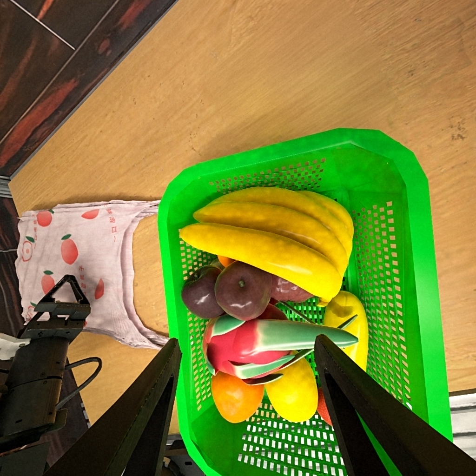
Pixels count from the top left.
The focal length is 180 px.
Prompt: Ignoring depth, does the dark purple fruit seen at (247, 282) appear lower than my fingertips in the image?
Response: No.

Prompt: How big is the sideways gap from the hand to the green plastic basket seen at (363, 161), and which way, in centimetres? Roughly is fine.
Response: Right by 12 cm.

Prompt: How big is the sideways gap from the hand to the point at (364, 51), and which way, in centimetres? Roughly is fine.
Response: Right by 17 cm.

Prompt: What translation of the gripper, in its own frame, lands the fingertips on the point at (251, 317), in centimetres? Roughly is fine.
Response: Right by 1 cm, then down by 6 cm, then forward by 7 cm.

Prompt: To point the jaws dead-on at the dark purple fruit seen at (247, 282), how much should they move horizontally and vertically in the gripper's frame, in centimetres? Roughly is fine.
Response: Right by 1 cm, then down by 3 cm.

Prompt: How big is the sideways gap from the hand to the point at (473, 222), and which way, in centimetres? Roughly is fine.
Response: Right by 27 cm.

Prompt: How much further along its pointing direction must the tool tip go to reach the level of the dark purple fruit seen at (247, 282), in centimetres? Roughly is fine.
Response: About 8 cm.

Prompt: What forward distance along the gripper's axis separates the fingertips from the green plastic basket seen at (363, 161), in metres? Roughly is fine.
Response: About 0.12 m.

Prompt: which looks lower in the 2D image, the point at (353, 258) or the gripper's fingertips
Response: The gripper's fingertips.

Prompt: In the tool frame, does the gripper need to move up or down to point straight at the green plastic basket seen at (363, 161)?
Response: Up.

